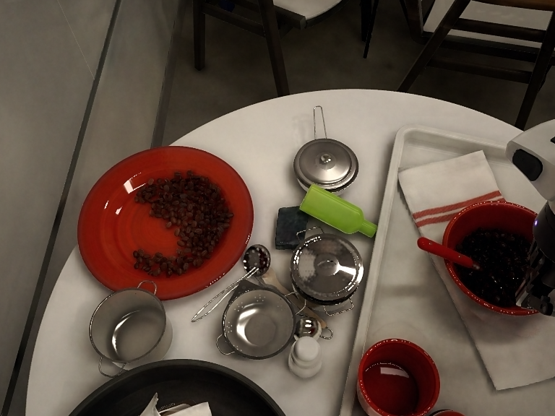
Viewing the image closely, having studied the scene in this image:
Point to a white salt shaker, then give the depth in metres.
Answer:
[310, 355], 0.616 metres

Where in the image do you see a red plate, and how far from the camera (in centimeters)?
[116,228], 78.3 centimeters

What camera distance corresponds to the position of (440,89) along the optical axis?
1858 mm

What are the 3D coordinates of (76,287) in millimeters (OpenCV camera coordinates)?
(-286, 114, 740)

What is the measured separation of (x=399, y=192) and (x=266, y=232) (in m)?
0.216

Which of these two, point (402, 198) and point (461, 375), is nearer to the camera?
point (461, 375)

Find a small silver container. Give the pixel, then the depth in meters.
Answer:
[246, 317], 0.704 meters

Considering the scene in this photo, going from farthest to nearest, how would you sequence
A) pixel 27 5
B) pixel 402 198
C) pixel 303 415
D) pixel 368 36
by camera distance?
pixel 368 36
pixel 27 5
pixel 402 198
pixel 303 415

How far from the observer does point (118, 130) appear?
133.3 cm

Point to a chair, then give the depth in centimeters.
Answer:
(274,29), 145.3 centimeters

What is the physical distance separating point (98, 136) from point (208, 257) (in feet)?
1.978

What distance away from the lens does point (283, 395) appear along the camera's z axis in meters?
0.662

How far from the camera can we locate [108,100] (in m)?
1.263

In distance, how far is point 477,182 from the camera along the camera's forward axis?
79.1 centimetres

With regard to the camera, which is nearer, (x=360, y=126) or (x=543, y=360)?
(x=543, y=360)

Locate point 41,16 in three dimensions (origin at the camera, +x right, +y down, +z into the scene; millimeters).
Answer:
(-415, -337, 912)

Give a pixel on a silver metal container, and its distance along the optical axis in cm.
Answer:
[115,336], 70.3 cm

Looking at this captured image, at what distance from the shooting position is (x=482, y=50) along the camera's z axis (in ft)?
4.589

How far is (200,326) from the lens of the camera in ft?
2.326

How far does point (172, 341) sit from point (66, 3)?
27.94 inches

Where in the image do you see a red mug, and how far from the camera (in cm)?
(397, 380), 65.9 cm

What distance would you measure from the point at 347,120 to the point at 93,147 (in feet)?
2.008

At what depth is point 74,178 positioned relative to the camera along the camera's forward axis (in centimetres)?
107.4
